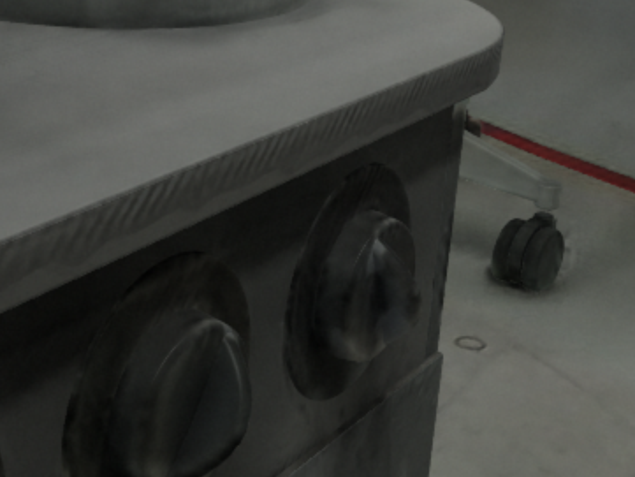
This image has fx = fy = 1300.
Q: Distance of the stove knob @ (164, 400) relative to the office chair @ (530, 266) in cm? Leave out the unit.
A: 108.8
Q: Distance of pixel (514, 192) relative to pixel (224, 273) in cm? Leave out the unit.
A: 110.0
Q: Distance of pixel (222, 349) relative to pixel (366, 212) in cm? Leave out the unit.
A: 7.2
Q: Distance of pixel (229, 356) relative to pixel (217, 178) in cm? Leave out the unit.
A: 3.6
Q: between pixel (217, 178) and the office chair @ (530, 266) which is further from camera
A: office chair @ (530, 266)
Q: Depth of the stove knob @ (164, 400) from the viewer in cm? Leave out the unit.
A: 24.4
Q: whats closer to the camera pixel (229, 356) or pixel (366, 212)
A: pixel (229, 356)
